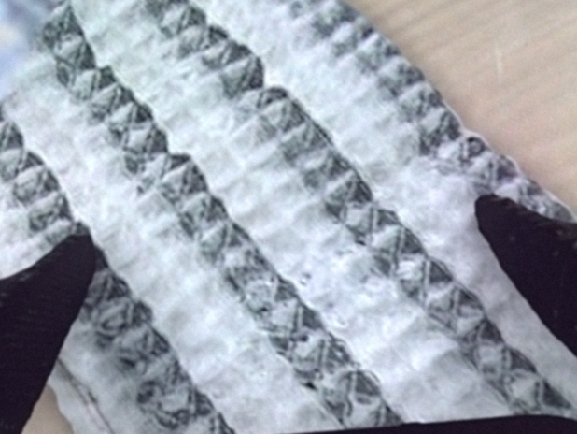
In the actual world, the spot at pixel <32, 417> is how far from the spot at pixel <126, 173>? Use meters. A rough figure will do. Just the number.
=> 0.07
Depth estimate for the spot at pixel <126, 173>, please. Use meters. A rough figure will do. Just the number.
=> 0.13
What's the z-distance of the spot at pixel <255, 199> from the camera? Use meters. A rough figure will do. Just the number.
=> 0.13
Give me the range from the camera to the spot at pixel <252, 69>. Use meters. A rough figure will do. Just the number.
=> 0.14
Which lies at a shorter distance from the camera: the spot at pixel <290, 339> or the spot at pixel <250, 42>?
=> spot at pixel <290, 339>
